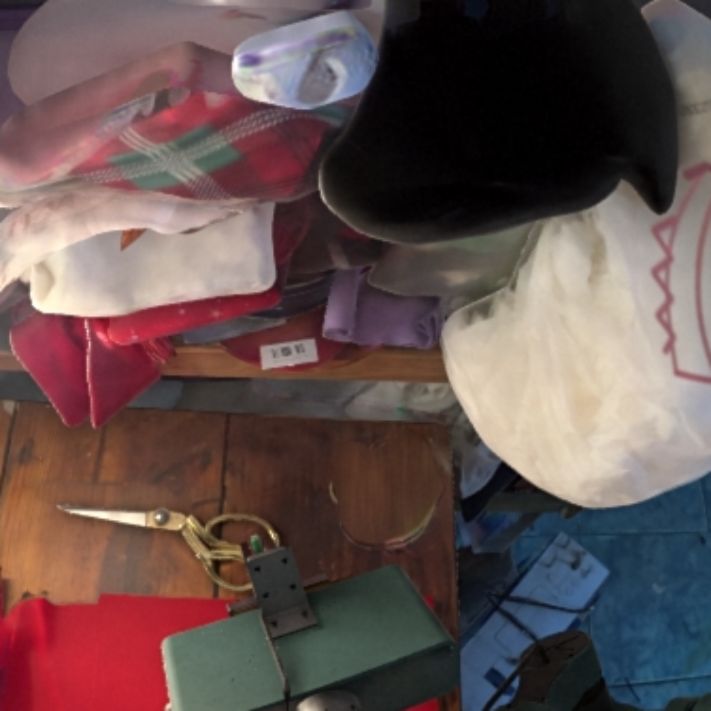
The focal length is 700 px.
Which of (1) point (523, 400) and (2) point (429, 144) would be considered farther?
(1) point (523, 400)

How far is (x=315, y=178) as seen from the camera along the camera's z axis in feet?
1.214

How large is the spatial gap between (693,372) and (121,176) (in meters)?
0.339

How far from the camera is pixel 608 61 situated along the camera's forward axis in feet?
1.077

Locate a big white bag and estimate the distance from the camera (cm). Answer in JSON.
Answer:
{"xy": [659, 325], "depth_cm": 39.2}

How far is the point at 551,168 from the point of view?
0.312 meters

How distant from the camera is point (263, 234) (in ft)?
1.379

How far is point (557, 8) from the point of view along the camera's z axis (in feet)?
1.003

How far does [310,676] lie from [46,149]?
30.0 centimetres

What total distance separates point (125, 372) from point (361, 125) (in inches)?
10.63

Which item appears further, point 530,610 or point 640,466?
point 530,610

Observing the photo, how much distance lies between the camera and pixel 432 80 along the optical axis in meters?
0.307

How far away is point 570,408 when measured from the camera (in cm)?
43.9

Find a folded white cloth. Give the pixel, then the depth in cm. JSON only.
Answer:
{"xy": [121, 246], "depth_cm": 40.5}

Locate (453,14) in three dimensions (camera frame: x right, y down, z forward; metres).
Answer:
(0.045, -0.161, 0.298)

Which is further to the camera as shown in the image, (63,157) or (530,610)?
(530,610)

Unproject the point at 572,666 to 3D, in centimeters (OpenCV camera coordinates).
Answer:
(15.3, 21.8, 43.9)

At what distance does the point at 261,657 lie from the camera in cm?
34.4

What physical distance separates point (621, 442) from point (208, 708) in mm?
297
